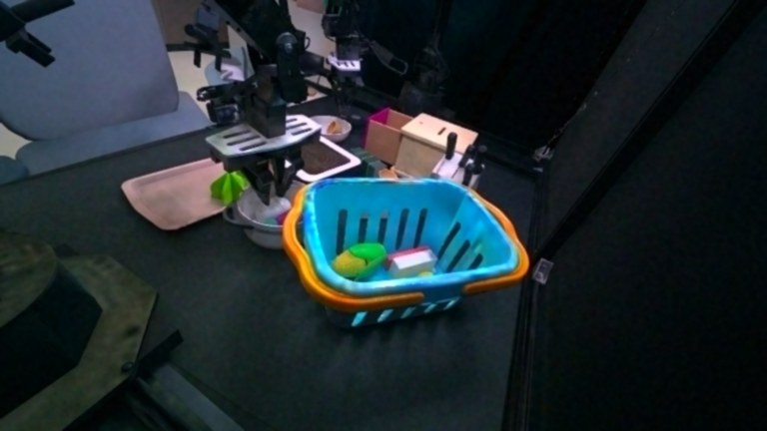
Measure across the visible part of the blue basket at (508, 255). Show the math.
Real size: about 18.5 cm
Edge pixels: (392, 178), (417, 315)
Size in the image = sqrt((417 - 392)^2 + (315 - 178)^2) = 139 px
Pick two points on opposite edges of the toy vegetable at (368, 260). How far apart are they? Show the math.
Real size: about 4.2 cm
Edge pixels: (365, 243), (371, 273)
Size in the image = sqrt((371 - 365)^2 + (273 - 243)^2) = 31 px
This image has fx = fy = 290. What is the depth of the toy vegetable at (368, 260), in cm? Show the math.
Depth = focal length * real size / size in the image = 290 * 4.2 / 31 = 39.3 cm
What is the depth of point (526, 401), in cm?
31.4
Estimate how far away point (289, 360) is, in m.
0.313
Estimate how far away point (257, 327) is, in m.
0.334
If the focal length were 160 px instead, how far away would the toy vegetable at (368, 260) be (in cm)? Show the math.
Depth = focal length * real size / size in the image = 160 * 4.2 / 31 = 21.7 cm
